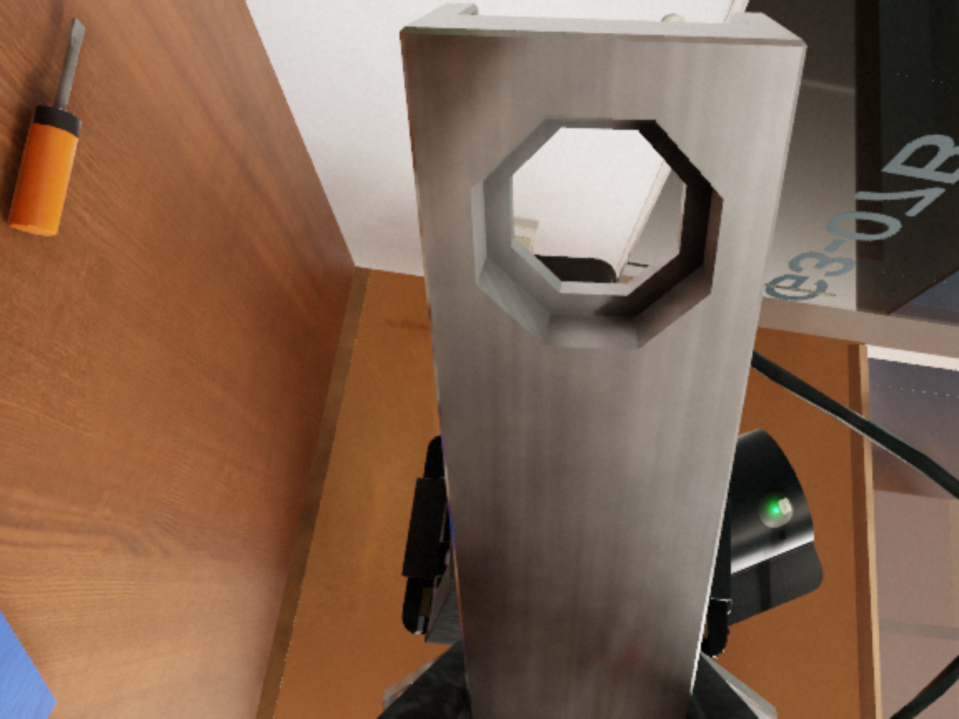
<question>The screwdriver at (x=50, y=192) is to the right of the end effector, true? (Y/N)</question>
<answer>N</answer>
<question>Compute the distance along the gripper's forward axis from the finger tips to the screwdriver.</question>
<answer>27.0 centimetres</answer>
